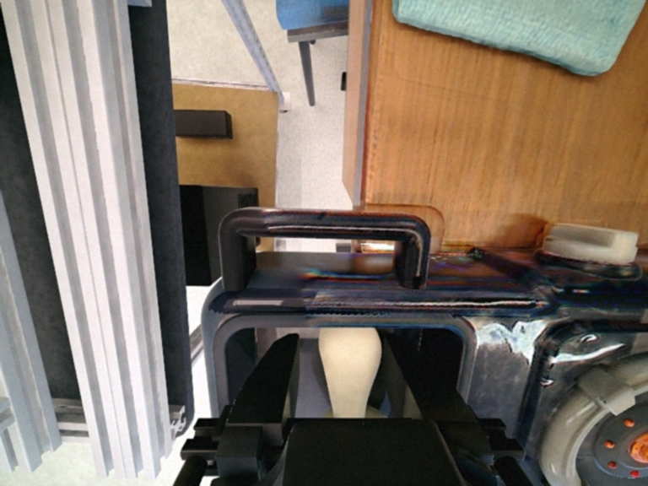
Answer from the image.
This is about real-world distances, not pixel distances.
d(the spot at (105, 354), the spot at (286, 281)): 0.14 meters
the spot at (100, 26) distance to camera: 0.10 meters
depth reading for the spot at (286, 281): 0.09 meters
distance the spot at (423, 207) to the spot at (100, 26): 0.17 meters
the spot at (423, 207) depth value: 0.12 meters
